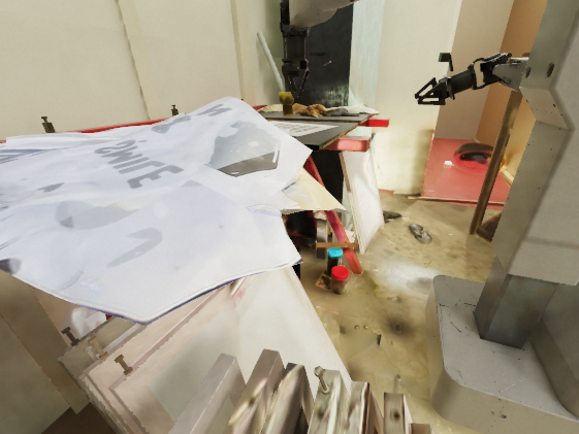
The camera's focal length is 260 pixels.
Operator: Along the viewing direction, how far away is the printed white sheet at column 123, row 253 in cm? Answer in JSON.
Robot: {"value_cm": 22.5}
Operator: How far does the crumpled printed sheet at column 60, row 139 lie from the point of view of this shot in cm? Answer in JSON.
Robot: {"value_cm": 44.5}
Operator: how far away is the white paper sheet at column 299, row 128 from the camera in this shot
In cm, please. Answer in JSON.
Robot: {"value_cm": 81.1}
